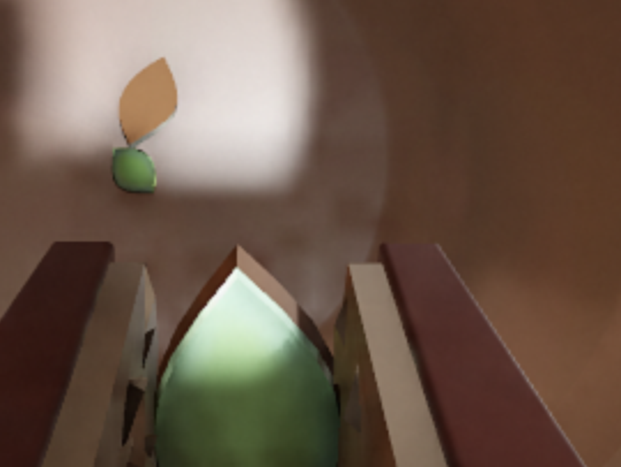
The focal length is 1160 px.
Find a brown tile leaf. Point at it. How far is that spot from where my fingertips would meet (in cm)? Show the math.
Where the fingertips would meet: at (246, 428), depth: about 7.2 cm
Brown tile leaf: at (136, 102), depth: about 25.5 cm
Ahead = object depth - fingertip depth = 25.5 - 7.2 = 18.3 cm
Right of the fingertips: about -3.3 cm
Down from the fingertips: about -5.3 cm
Straight-line distance = sqrt(ahead^2 + right^2 + down^2) = sqrt(18.3^2 + (-3.3)^2 + (-5.3)^2) = 19.3 cm
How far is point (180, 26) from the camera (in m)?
0.262
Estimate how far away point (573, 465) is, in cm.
4.4
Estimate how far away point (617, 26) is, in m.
0.185
